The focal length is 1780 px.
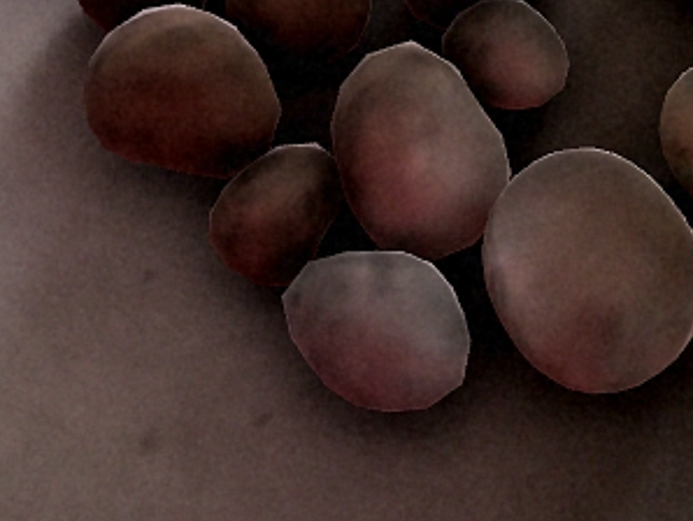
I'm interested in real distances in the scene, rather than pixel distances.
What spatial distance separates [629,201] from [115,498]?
119 millimetres

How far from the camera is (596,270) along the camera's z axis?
1.069 ft

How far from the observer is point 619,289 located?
32.5cm

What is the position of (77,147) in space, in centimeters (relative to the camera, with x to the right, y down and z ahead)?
(-6.1, -2.5, 40.2)

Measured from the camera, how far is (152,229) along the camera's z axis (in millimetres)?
388

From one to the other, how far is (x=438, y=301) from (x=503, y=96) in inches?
2.11

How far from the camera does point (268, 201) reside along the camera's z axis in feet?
1.175

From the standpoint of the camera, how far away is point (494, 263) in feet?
1.113

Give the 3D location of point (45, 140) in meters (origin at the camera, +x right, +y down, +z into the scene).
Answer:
(-0.068, -0.027, 0.404)

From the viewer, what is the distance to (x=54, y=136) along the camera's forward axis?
0.404 meters

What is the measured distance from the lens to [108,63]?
37.1 cm

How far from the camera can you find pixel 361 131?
35.5cm

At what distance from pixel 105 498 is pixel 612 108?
5.29 inches

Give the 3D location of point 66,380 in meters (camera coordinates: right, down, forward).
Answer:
(-0.059, 0.025, 0.375)

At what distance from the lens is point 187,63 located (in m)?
0.363
